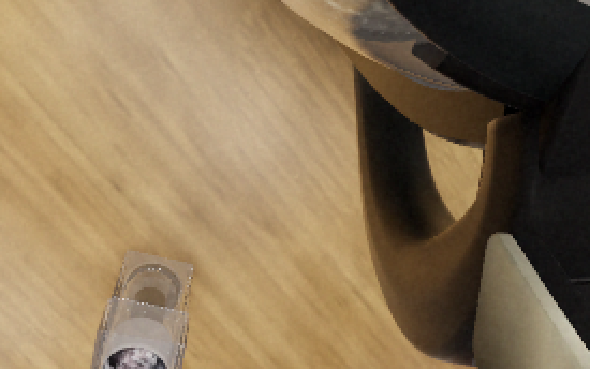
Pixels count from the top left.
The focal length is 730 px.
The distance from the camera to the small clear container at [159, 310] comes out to 0.321 m.
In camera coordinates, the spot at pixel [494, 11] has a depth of 0.105 m.
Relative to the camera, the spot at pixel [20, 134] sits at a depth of 0.344 m.
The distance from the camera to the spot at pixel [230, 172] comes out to 0.359 m.
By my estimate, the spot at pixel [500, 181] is 0.127 m from the camera.
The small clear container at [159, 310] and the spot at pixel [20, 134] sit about 0.110 m from each other.
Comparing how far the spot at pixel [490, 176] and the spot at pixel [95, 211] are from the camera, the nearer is the spot at pixel [490, 176].
